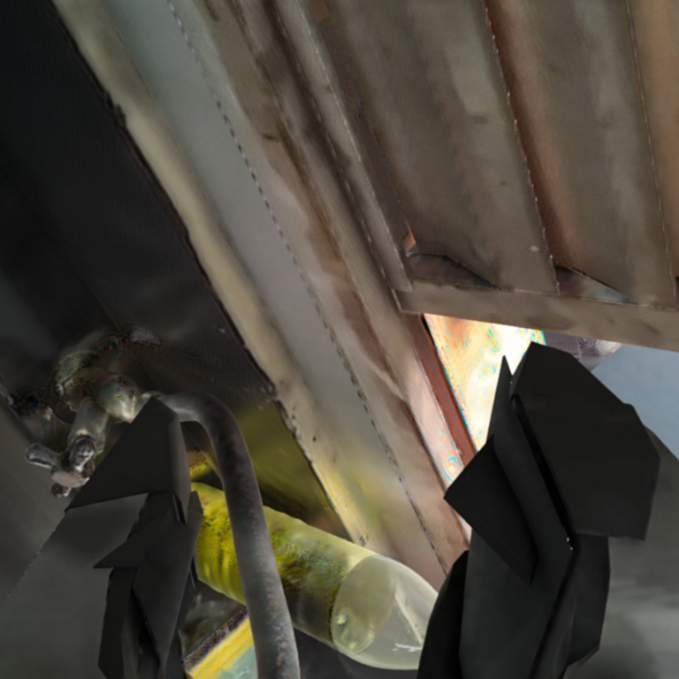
Prompt: quick check: the metal tap handle left or right of the tool tip
Response: left

Prompt: Left or right of the claw is the metal tap @ (110, 395)?
Response: left

Prompt: From the fingertips, how far forward (along the gripper axis) is the point at (213, 413) in millimetres? Leave out the unit.
Response: 175

Prompt: What lateral offset separates the tap spout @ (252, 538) from the gripper's fingertips in millimetres?
Response: left by 33

Prompt: Please report the left/right offset of the point at (213, 413) from the gripper. I need it in millimetres.
Response: left by 59

